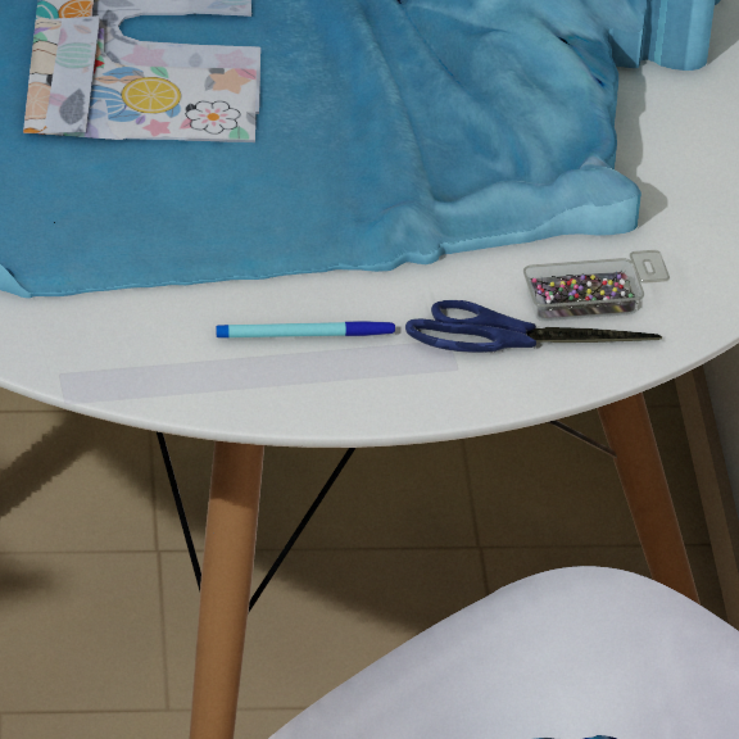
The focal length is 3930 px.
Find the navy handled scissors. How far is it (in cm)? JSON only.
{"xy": [516, 329], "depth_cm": 310.2}
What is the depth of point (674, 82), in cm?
338.7
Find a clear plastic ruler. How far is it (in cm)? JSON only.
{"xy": [249, 373], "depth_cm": 305.1}
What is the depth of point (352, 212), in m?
3.199
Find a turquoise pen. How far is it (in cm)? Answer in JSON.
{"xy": [288, 327], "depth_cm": 308.5}
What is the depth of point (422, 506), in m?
4.132
